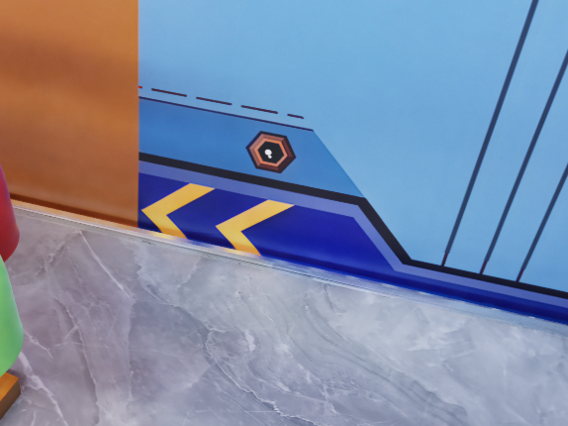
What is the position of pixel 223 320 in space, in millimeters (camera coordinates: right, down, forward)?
(-57, 101, 725)

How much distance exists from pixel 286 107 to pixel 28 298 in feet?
0.989

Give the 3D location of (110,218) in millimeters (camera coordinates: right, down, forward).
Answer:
(-192, 6, 845)

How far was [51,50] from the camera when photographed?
73.0 centimetres

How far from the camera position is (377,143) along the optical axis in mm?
728

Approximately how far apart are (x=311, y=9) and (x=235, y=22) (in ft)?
0.222

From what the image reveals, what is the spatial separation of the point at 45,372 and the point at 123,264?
0.505 feet

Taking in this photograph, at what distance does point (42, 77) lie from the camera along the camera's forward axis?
2.465ft

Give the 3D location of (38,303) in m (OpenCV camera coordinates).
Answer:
(-0.231, 0.085, 0.709)

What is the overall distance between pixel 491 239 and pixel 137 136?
359 mm

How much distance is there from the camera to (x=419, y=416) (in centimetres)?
66.8

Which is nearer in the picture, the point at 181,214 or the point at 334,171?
the point at 334,171

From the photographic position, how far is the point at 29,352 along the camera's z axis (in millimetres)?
663

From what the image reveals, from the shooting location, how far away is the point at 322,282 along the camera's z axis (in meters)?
0.788

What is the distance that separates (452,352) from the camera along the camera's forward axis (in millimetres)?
734

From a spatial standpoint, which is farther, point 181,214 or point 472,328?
point 181,214

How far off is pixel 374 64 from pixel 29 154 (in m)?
0.378

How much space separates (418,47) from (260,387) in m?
0.316

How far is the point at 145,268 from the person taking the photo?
768mm

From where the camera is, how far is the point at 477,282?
0.804 metres
